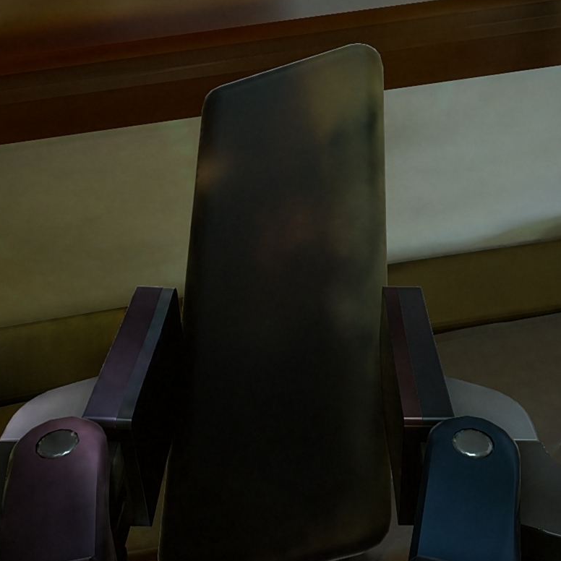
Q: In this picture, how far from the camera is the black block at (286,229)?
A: 0.145m
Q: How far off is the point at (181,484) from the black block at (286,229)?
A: 0.054m
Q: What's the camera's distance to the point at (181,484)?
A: 0.126m
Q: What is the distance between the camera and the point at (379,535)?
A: 0.122m
